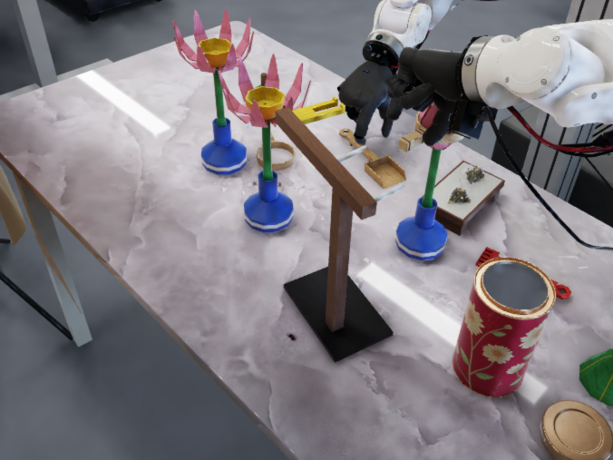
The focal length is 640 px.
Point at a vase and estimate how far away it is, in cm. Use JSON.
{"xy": [229, 151], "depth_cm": 119.9}
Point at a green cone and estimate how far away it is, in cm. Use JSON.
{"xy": [609, 375], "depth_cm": 87.6}
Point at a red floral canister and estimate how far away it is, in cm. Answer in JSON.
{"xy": [505, 347], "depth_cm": 81.2}
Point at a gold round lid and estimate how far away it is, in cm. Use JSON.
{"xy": [577, 441], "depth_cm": 82.0}
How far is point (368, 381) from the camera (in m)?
0.893
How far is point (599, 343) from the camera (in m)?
0.965
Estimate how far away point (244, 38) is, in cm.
111.2
